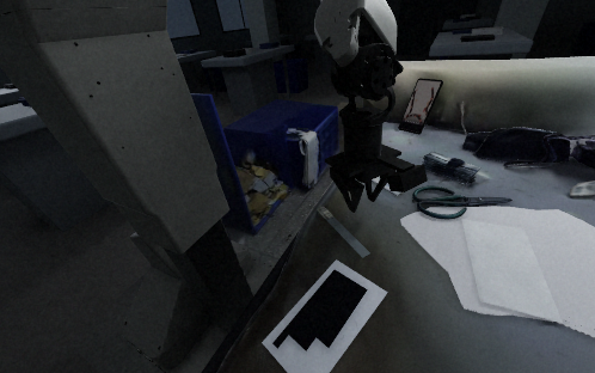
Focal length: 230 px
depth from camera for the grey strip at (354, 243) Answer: roughly 39.5 centimetres
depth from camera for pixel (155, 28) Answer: roughly 38.6 centimetres
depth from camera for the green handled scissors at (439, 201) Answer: roughly 44.1 centimetres
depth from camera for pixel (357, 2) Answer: roughly 28.8 centimetres
